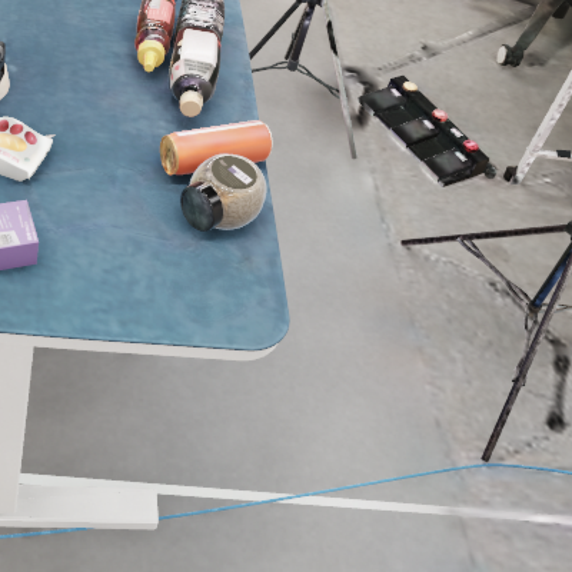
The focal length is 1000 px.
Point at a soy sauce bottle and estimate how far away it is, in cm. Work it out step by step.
Location: (189, 53)
Opposite edges: (173, 46), (220, 53)
Size in the image = sqrt((220 - 173)^2 + (53 - 46)^2) = 48 px
Real size ≈ 6.9 cm
Depth = focal length * real size / size in the image = 1000 * 6.9 / 48 = 143.8 cm
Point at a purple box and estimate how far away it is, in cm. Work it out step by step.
Location: (13, 245)
Opposite edges: (0, 203), (11, 268)
Size in the image = sqrt((11 - 0)^2 + (268 - 203)^2) = 66 px
Real size ≈ 8.1 cm
Depth = focal length * real size / size in the image = 1000 * 8.1 / 66 = 122.7 cm
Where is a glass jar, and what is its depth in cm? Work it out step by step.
Location: (229, 180)
Opposite edges: (212, 157), (251, 220)
Size in the image = sqrt((251 - 212)^2 + (220 - 157)^2) = 74 px
Real size ≈ 9.5 cm
Depth = focal length * real size / size in the image = 1000 * 9.5 / 74 = 128.4 cm
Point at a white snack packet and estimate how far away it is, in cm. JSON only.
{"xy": [9, 156], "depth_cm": 127.1}
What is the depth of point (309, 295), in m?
2.23
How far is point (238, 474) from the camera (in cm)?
189.2
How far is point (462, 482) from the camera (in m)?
1.96
